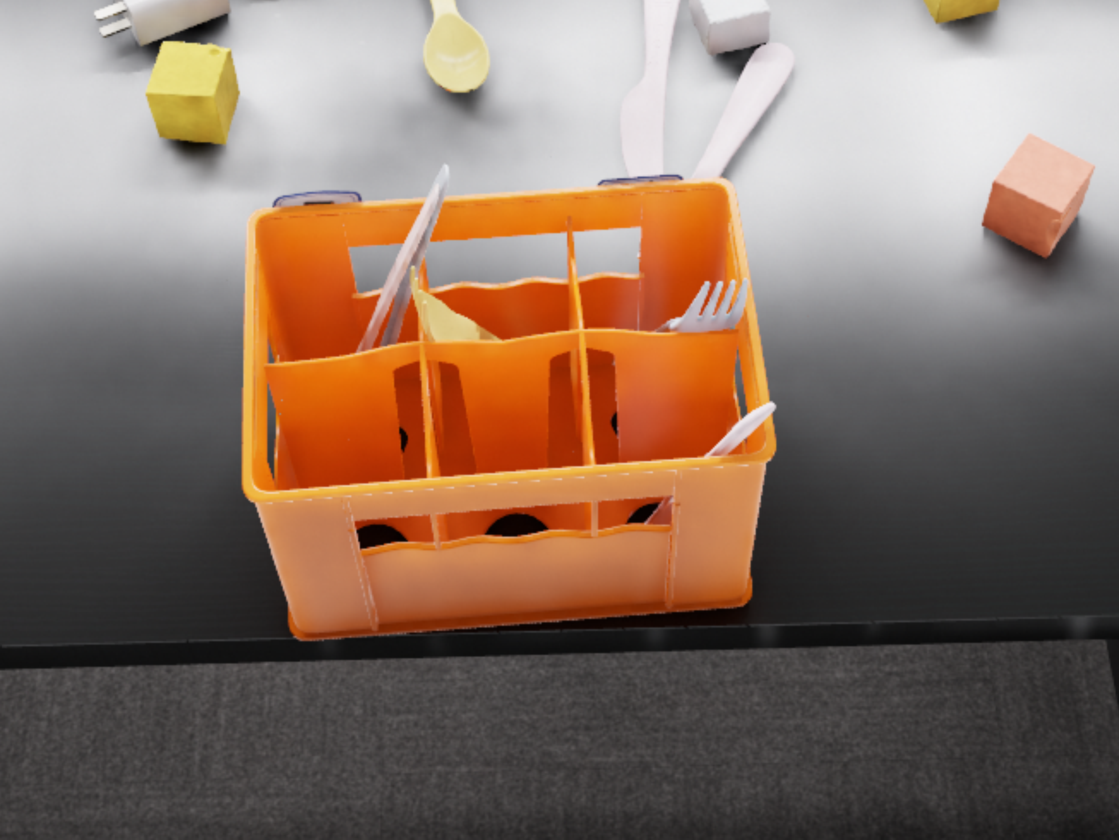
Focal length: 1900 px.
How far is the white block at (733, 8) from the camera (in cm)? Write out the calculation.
True size ≈ 4.0 cm
Edges: (692, 19), (765, 1)
Size in the image = √((765 − 692)² + (19 − 1)²) = 75 px
Depth = focal length × true size ÷ size in the image = 1900 × 4.0 ÷ 75 = 101.3 cm
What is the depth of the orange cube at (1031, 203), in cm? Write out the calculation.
True size ≈ 4.9 cm
Edges: (1013, 241), (1060, 147)
Size in the image = √((1060 − 1013)² + (241 − 147)²) = 105 px
Depth = focal length × true size ÷ size in the image = 1900 × 4.9 ÷ 105 = 88.7 cm
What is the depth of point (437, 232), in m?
0.78
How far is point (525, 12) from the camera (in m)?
0.99
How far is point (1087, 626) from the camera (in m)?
0.81
